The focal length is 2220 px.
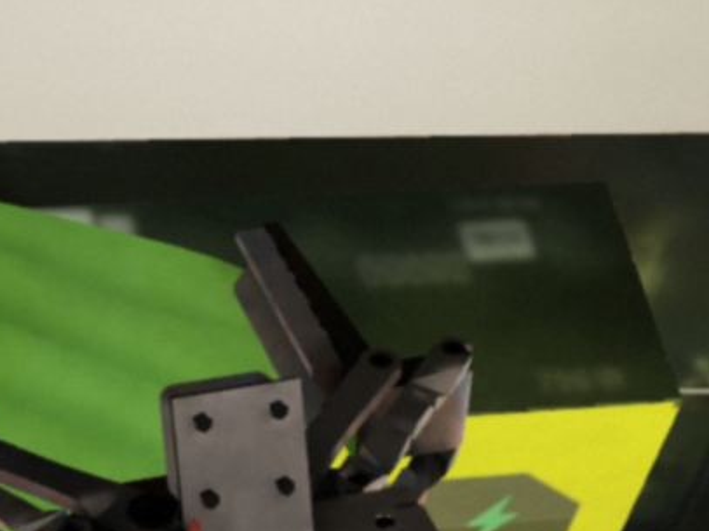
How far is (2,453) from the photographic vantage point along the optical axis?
482 millimetres

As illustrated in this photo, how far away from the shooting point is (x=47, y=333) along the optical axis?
618 mm

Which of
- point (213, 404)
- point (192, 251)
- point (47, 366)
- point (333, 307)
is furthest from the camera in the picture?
point (192, 251)

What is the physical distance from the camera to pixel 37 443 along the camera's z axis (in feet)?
1.93

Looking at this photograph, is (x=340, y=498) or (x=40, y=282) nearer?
(x=340, y=498)

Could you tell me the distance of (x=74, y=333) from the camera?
0.62 meters

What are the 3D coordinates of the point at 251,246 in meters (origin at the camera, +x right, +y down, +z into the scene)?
(-0.026, -0.005, 0.567)

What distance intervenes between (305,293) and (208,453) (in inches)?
4.33

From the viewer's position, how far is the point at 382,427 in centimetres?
49.9

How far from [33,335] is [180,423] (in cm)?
17.8

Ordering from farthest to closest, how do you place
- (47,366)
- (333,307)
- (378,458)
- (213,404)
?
(47,366), (333,307), (378,458), (213,404)

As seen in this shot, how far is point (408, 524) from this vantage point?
0.47 meters

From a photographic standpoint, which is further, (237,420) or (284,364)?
(284,364)

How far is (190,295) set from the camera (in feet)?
2.09

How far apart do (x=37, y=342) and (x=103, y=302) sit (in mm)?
23

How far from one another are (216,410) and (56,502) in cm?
5.2

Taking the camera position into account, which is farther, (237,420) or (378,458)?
(378,458)

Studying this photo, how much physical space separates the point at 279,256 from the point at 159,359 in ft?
0.22

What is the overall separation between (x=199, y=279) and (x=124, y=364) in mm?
39

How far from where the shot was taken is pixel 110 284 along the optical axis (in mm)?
633

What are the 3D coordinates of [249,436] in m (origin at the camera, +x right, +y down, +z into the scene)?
(-0.021, 0.034, 0.448)

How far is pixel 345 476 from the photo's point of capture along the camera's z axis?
1.594 feet

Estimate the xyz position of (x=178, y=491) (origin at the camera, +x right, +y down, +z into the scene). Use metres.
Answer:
(-0.035, 0.046, 0.446)
